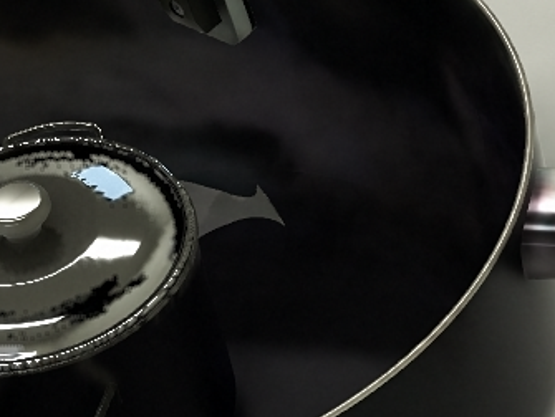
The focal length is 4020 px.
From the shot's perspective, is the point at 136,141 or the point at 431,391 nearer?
the point at 431,391

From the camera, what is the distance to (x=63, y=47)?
1.202 m

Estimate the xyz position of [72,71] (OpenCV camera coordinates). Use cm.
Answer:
(-6.2, -4.1, 120.9)

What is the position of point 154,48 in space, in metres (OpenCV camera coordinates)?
(-0.037, -0.048, 1.206)

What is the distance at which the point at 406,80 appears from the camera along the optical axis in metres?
1.175

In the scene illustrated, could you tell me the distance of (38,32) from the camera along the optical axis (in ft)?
3.926

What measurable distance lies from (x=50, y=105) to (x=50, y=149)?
0.269ft

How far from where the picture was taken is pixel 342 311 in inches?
46.26

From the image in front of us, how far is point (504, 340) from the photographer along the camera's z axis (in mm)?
1043

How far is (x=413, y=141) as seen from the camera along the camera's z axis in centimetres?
118.8

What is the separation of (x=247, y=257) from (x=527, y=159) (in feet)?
0.544

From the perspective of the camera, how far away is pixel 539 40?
4.172ft

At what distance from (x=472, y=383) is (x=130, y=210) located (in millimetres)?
125

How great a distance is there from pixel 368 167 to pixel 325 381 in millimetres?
78

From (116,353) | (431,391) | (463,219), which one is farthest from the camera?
(463,219)

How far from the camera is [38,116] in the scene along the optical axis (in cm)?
121.6

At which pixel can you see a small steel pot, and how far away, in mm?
(111, 407), 1099 mm

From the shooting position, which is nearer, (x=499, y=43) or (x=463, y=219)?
(x=499, y=43)
